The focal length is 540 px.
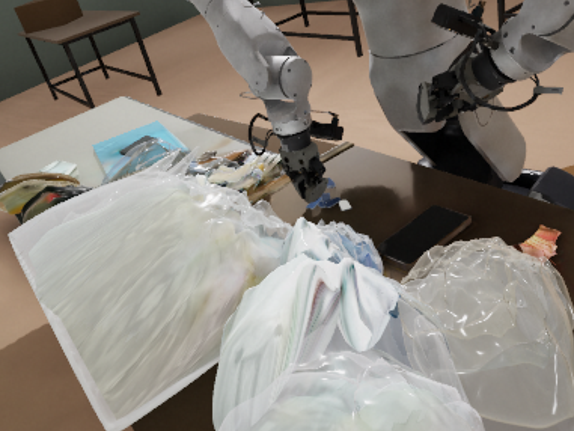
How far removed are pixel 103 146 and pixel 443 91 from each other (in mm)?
1188

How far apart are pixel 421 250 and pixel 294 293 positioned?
32.4cm

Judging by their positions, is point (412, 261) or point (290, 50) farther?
point (290, 50)

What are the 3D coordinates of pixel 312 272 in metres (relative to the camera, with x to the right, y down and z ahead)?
(0.031, 0.068, 0.659)

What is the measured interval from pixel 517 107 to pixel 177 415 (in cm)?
60.7

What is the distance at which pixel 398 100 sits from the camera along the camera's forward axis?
1209 millimetres

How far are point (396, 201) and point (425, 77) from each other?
0.970ft

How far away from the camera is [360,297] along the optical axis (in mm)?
662

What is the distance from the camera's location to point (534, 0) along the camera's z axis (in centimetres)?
63.5

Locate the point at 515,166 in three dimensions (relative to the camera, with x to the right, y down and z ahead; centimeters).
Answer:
(62.1, -13.4, 148.2)

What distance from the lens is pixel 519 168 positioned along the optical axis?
1.50 metres

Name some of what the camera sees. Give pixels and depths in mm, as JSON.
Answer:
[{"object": "large clear bag", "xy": [509, 374], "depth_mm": 565}, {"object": "translucent white bag", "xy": [274, 327], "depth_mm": 593}]

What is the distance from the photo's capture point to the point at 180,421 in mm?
711

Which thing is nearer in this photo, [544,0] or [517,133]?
[544,0]

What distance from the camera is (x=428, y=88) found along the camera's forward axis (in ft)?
2.64

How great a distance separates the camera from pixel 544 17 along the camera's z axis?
0.62m

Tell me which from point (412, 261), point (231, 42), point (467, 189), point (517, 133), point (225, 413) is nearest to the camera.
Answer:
point (225, 413)

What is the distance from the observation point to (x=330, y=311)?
64.4 centimetres
